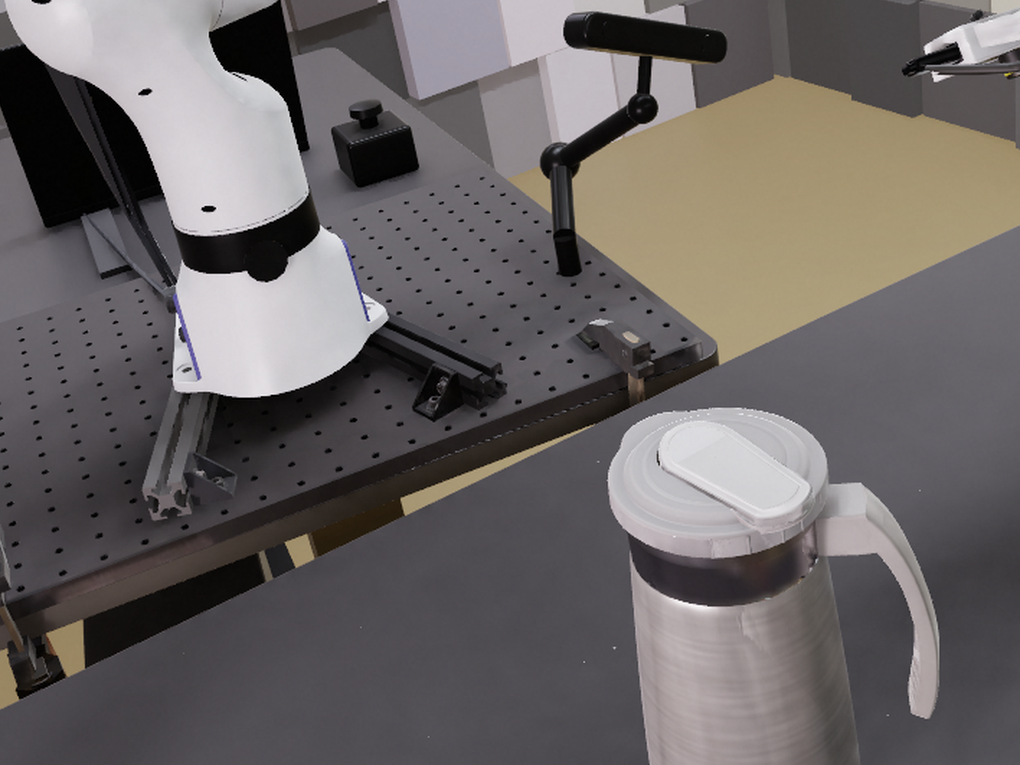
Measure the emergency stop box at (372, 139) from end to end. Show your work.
Actual size ≈ 9.6 cm
Edge pixels: (361, 101), (385, 179)
Size in pixels = √((385 − 361)² + (179 − 101)²) = 82 px
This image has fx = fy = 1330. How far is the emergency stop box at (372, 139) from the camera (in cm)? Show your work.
Distance from the camera = focal length × actual size / size in pixels = 1330 × 9.6 / 82 = 155.7 cm
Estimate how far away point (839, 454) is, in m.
0.909
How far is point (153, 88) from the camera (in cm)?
94.0
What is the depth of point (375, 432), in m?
1.041
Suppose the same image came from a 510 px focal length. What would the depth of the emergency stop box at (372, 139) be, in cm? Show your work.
Distance from the camera = focal length × actual size / size in pixels = 510 × 9.6 / 82 = 59.7 cm
